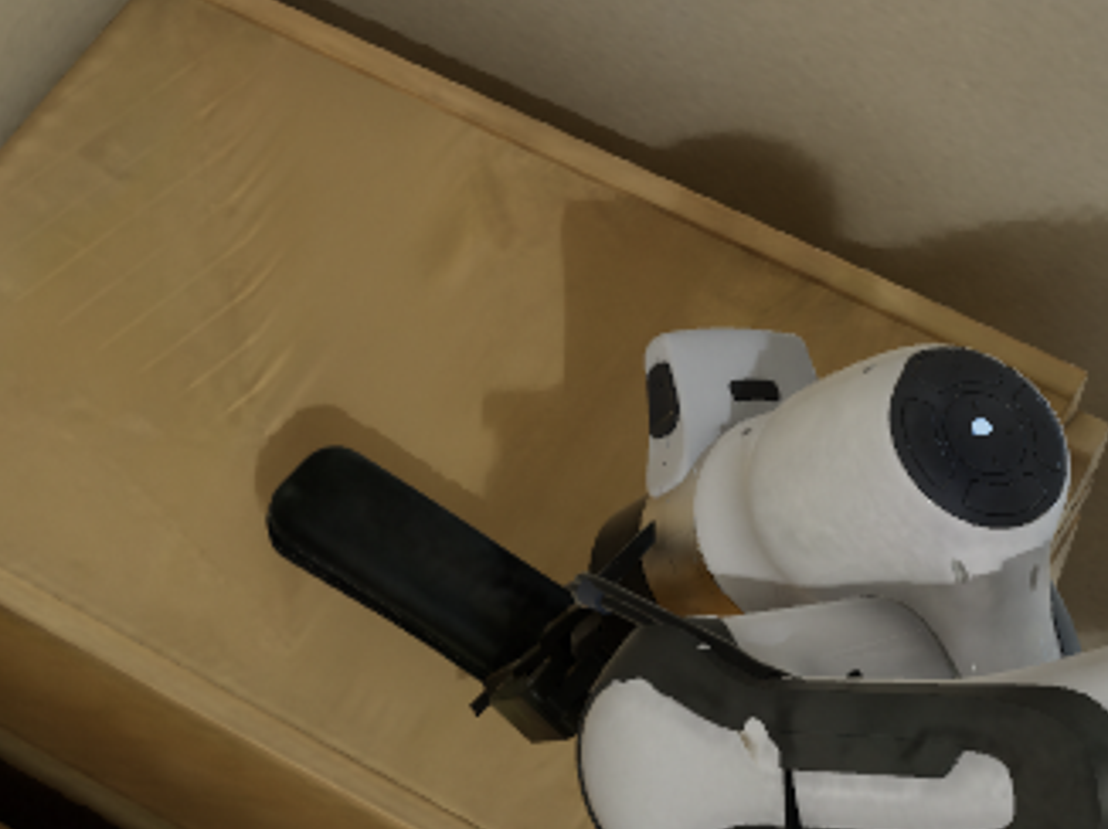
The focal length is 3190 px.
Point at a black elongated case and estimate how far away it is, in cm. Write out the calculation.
Location: (477, 620)
Edge pixels: (381, 614), (447, 510)
Size in the image = sqrt((447 - 381)**2 + (614 - 510)**2) = 123 px
Actual size ~ 5.6 cm
Depth = focal length * actual size / size in the image = 3190 * 5.6 / 123 = 145.2 cm
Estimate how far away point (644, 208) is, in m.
1.635
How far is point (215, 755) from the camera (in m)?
1.511
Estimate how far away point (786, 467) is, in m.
1.135
